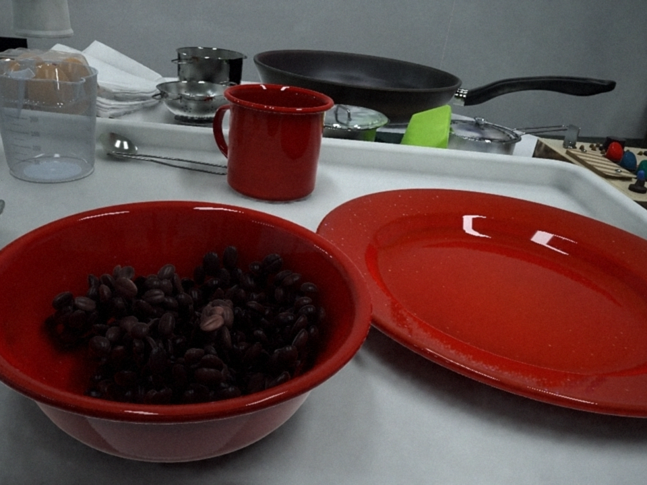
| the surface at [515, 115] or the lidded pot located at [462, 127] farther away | surface at [515, 115] |
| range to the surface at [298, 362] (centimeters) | 24 |
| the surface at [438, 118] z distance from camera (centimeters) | 65 |
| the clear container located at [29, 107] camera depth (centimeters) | 40 |
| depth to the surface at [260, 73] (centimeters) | 80 |
